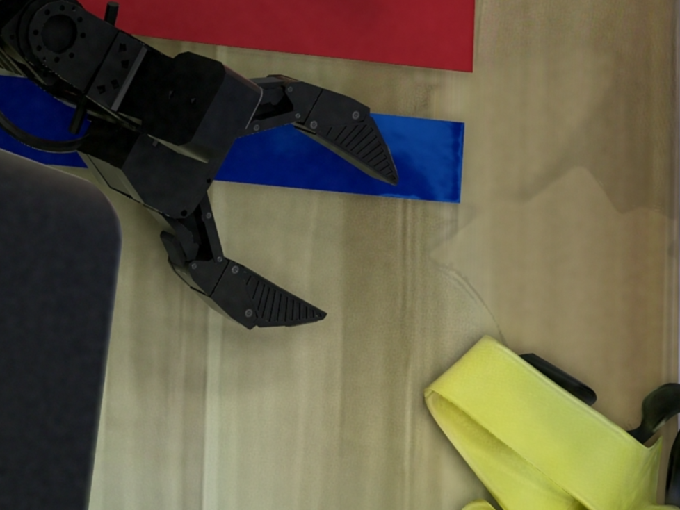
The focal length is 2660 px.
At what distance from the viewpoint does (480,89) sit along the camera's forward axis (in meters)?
1.621

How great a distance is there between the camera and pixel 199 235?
147.8cm

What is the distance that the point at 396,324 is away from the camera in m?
1.594

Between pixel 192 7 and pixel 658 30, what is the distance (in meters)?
0.294

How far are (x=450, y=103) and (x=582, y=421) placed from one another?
208mm

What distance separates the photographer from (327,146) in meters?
1.517

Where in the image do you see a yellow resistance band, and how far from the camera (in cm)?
(477, 401), 157.0 cm

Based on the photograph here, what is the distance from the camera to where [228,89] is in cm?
134.2

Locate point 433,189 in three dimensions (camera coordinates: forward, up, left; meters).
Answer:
(1.605, 0.040, -0.056)

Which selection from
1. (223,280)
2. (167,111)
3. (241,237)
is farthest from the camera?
(241,237)

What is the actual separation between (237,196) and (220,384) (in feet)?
0.368

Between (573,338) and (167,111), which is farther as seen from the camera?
(573,338)

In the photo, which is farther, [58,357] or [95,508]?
[95,508]

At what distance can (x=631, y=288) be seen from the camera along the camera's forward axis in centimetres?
163.1

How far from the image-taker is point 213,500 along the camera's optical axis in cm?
155.8

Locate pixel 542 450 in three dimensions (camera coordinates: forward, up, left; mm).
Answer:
(1571, -116, -120)

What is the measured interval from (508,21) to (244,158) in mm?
188

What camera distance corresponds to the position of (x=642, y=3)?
1.651m
